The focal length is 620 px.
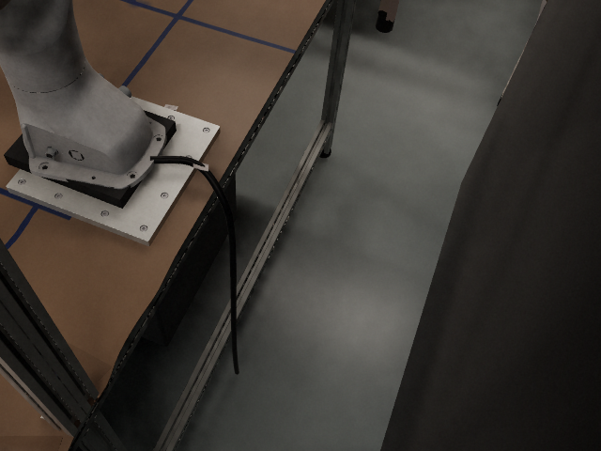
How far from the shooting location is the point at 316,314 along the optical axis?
5.716 feet

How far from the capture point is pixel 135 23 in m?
1.168

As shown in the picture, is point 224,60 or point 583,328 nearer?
point 583,328

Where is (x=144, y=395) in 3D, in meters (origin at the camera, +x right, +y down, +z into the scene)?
(-0.403, 0.437, 1.583)

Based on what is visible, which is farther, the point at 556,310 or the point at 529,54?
the point at 529,54

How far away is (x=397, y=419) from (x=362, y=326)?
0.355m

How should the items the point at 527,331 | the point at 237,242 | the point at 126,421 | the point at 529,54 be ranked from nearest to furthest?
the point at 527,331 → the point at 529,54 → the point at 126,421 → the point at 237,242

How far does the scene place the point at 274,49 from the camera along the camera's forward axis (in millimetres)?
1154

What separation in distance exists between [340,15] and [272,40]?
1.596 ft

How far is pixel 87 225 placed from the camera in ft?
3.011

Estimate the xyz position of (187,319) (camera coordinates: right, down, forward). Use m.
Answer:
(-0.314, 0.261, 1.705)

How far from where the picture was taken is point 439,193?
2.006 metres

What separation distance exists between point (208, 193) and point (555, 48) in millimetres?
644

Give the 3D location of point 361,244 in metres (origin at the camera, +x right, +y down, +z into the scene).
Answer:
(0.183, 0.058, 1.878)

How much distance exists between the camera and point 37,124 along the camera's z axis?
0.861m

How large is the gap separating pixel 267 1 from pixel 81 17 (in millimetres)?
361

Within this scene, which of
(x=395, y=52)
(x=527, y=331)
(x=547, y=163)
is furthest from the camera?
(x=395, y=52)

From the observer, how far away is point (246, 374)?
1633 millimetres

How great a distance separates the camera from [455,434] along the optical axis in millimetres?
759

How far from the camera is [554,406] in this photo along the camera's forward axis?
463 millimetres

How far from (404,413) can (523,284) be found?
0.727 m

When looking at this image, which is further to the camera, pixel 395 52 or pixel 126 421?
pixel 395 52

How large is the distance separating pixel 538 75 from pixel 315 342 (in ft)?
2.935
